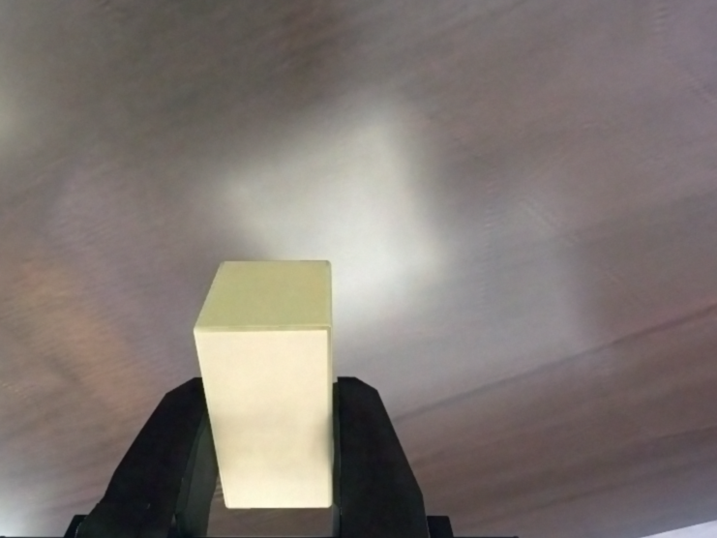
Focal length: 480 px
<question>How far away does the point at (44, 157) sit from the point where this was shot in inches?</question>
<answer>6.1 in</answer>
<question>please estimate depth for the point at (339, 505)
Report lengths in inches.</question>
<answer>3.5 in</answer>
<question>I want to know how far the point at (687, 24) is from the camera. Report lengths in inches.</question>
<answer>5.9 in</answer>
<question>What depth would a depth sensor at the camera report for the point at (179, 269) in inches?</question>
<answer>7.1 in</answer>
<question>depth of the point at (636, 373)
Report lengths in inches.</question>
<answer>8.8 in</answer>
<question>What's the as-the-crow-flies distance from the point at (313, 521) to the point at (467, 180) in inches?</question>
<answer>8.1 in</answer>
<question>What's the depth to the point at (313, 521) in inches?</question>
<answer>10.6 in</answer>
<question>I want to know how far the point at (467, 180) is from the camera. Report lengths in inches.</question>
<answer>6.7 in</answer>
